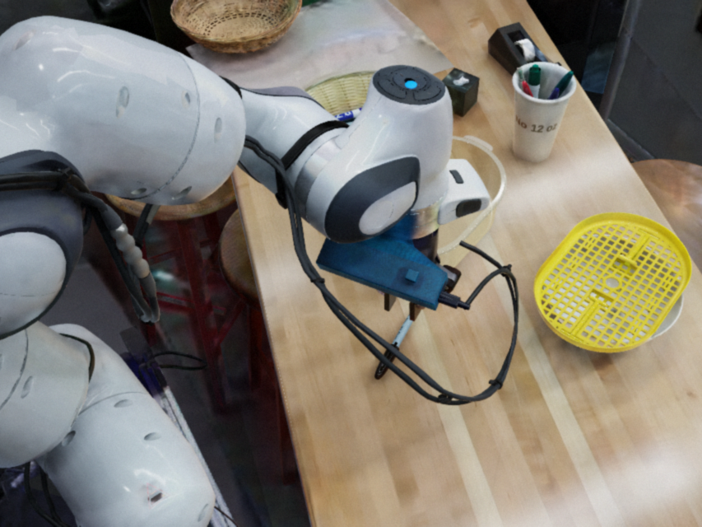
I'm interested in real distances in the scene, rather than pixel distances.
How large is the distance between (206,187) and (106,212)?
4.52 inches

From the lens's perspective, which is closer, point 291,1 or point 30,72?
point 30,72

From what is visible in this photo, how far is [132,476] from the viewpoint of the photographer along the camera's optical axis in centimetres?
70.0

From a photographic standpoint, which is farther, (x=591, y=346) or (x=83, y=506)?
(x=591, y=346)

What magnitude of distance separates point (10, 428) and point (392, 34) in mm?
1114

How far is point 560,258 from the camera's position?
110.1 centimetres

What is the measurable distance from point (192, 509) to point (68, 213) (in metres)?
0.318

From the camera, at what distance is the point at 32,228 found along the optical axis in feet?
1.523

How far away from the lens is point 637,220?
1.136 meters

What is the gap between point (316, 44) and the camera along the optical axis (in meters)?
1.527

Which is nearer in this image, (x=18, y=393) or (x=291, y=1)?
(x=18, y=393)

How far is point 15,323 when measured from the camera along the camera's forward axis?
0.485m

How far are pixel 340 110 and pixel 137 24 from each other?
1292 millimetres

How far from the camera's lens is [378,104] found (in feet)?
2.593

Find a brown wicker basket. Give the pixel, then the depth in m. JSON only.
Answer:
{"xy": [244, 44], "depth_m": 1.453}

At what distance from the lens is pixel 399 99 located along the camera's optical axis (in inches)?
30.88

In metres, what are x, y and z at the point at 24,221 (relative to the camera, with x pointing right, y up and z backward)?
(-0.172, 0.022, -0.461)

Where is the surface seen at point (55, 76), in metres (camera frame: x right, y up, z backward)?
(-0.171, 0.108, -0.508)

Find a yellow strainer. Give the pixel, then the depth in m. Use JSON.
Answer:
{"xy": [640, 224], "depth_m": 1.137}
